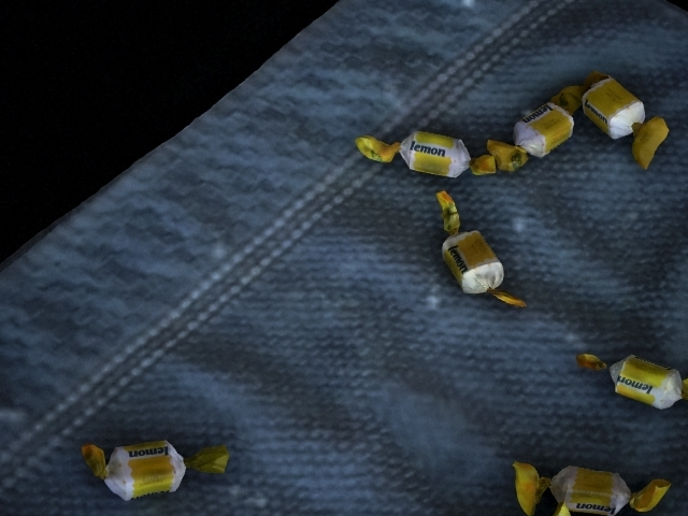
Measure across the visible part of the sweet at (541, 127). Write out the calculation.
True size ≈ 1.6 cm
Edge pixels: (531, 112), (556, 148)
Apparent size = √((556 - 531)² + (148 - 112)²) = 44 px
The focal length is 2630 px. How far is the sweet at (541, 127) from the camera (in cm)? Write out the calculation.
Distance = focal length · true size / apparent size = 2630 · 1.6 / 44 = 95.6 cm
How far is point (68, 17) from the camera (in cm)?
102.6
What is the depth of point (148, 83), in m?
1.004
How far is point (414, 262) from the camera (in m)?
0.938
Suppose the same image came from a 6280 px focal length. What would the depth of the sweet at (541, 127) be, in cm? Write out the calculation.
Distance = focal length · true size / apparent size = 6280 · 1.6 / 44 = 228.4 cm
